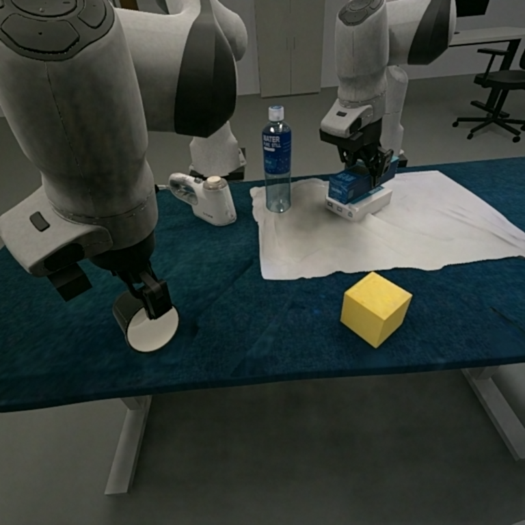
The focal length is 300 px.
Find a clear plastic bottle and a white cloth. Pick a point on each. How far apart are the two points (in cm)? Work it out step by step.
Clear plastic bottle: pixel (276, 203), depth ~ 73.4 cm
White cloth: pixel (439, 206), depth ~ 73.2 cm
Offset in the image plane ~ 39.9 cm
Depth offset = 73.4 - 73.2 = 0.2 cm
Straight-line distance = sqrt(offset in the image plane**2 + depth offset**2) = sqrt(39.9**2 + 0.2**2) = 39.9 cm
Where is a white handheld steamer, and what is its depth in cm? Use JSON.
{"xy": [219, 207], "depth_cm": 71.2}
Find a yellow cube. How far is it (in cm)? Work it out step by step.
Pixel: (381, 304)
Edge pixels: (354, 331), (392, 283)
Apparent span = sqrt((392 - 354)**2 + (331 - 283)**2) = 61 px
Real span ~ 9.6 cm
Depth = focal length * real span / apparent span = 300 * 9.6 / 61 = 47.2 cm
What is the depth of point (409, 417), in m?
1.053
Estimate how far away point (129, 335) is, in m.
0.485
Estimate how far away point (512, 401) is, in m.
1.068
